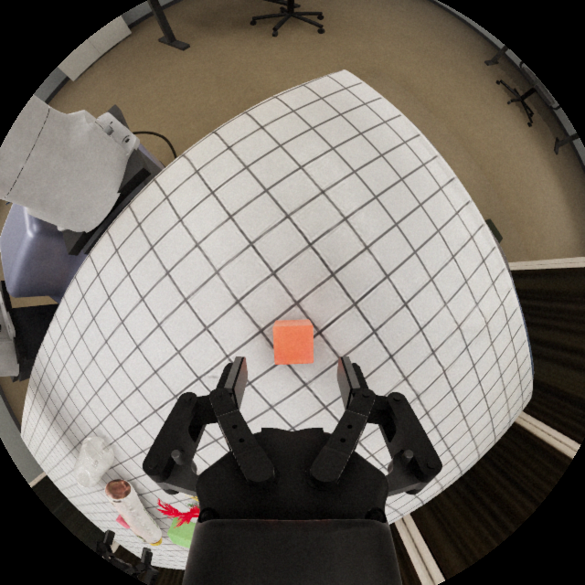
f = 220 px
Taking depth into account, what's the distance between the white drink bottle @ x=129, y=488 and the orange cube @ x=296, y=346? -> 42.9 cm
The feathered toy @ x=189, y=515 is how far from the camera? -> 18.7 cm
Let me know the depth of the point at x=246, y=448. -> 8.0 cm
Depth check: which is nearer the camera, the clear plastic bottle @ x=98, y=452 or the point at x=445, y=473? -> the clear plastic bottle @ x=98, y=452
